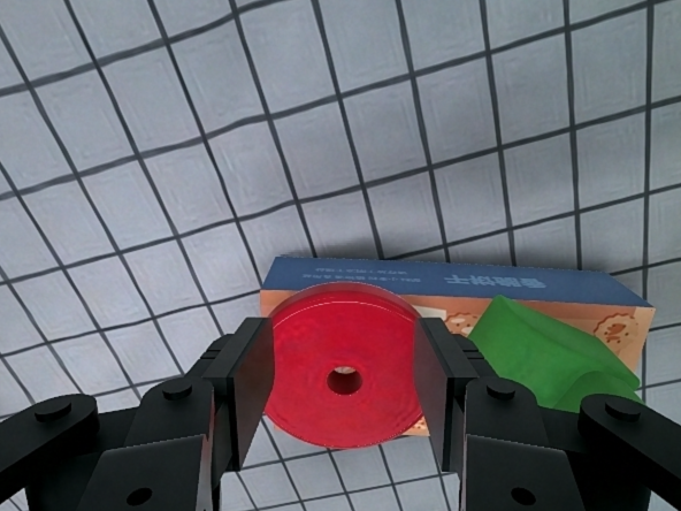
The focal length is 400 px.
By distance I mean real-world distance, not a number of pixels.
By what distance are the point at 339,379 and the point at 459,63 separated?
0.174 metres

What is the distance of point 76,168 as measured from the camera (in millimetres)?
225

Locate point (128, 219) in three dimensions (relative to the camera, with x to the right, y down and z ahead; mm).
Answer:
(-123, -21, 235)

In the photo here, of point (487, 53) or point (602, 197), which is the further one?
point (602, 197)

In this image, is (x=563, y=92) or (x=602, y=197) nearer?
(x=563, y=92)

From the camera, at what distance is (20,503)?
33.3cm

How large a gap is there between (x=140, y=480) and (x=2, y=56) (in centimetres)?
24.9

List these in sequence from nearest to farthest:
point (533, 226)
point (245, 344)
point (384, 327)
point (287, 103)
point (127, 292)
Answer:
point (245, 344)
point (384, 327)
point (287, 103)
point (533, 226)
point (127, 292)

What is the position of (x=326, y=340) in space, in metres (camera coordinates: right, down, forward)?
(-0.007, 0.040, 0.190)

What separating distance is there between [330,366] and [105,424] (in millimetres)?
131

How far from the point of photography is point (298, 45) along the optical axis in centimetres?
19.8

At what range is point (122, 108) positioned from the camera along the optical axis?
0.212 meters

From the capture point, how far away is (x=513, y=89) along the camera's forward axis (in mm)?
202

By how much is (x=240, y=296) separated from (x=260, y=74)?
5.10 inches

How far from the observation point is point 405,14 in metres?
0.191

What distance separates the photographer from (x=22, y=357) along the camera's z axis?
0.904 feet

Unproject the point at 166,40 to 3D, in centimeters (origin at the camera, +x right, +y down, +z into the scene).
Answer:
(-8.6, -10.6, 19.9)

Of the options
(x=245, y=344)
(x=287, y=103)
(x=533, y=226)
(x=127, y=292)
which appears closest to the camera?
(x=245, y=344)

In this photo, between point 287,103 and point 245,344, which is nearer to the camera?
point 245,344

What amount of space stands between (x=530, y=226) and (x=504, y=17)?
0.110 m

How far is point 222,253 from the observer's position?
242 mm

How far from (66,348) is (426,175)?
10.24 inches

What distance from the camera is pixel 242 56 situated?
201mm
